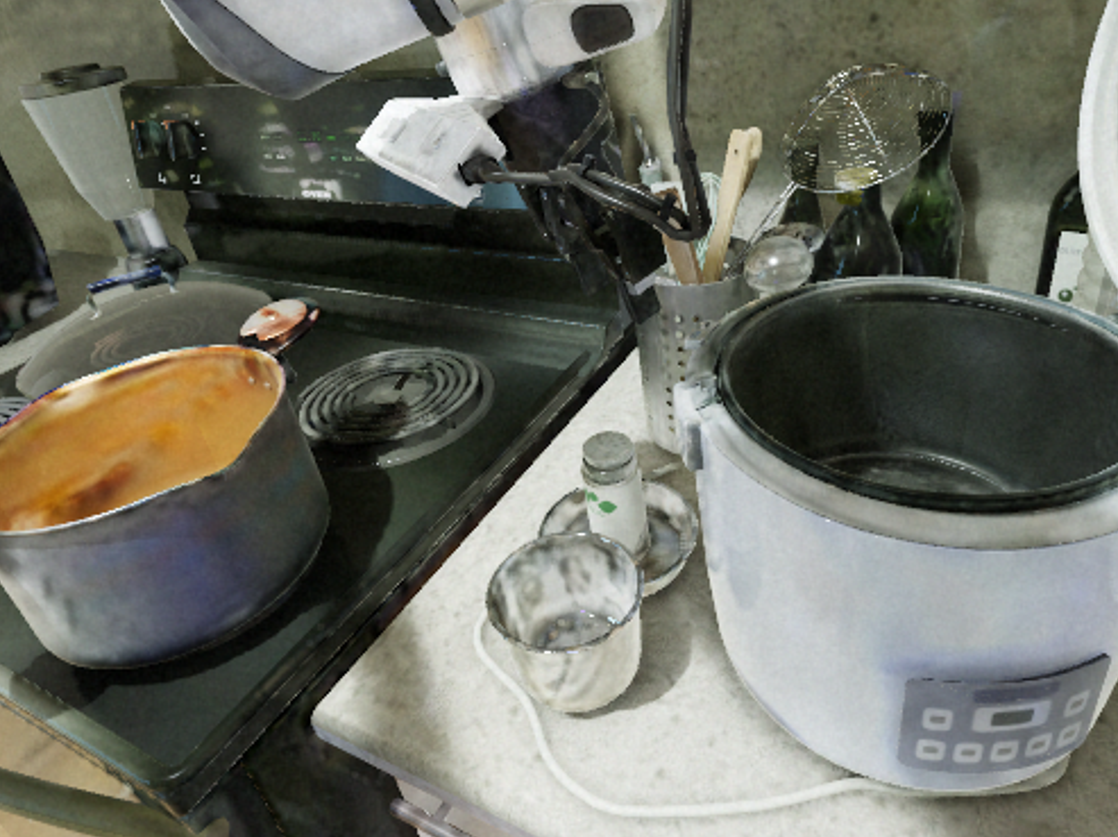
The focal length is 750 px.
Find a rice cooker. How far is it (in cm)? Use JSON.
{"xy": [1028, 423], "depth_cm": 51.0}
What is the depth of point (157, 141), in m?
1.070
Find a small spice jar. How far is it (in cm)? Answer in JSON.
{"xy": [620, 484], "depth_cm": 57.7}
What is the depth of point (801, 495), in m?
0.363
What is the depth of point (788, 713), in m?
0.450
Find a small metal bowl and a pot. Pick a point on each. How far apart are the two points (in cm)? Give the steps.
Small metal bowl: pixel (574, 640), depth ≈ 56.0 cm
Pot: pixel (175, 445), depth ≈ 68.1 cm
Difference across the image ≈ 38.6 cm
Depth difference = 68.1 - 56.0 = 12.1 cm
Distance = √(difference across the image² + depth difference²) = √(38.6² + 12.1²) = 40.5 cm
